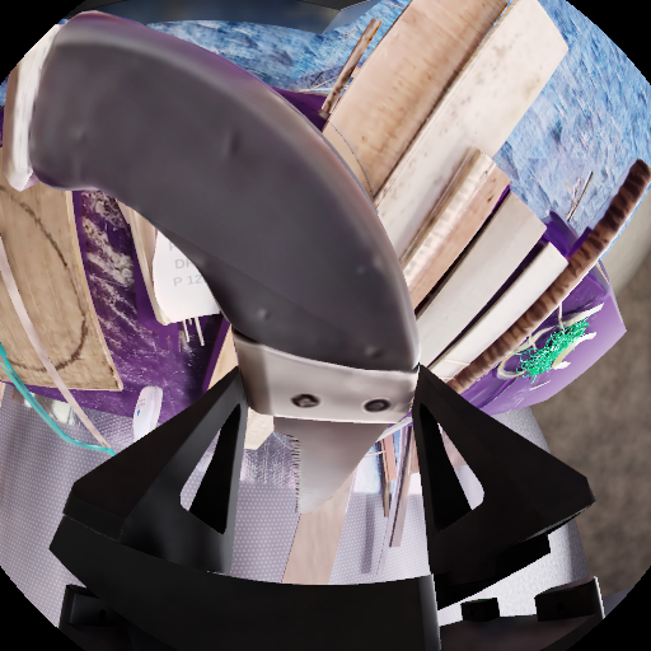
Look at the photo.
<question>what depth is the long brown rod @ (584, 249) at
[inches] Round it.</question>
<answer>Looks like 8 in.</answer>
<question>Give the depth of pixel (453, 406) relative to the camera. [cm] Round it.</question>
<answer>Estimated at 7 cm.</answer>
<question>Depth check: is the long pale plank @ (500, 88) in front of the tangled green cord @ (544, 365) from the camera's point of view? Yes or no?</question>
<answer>yes</answer>
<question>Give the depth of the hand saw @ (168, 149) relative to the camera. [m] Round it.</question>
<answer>0.04 m.</answer>
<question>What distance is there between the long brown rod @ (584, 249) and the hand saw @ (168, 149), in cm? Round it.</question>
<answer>My estimate is 37 cm.</answer>
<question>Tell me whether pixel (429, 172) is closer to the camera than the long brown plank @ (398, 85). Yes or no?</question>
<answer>no</answer>
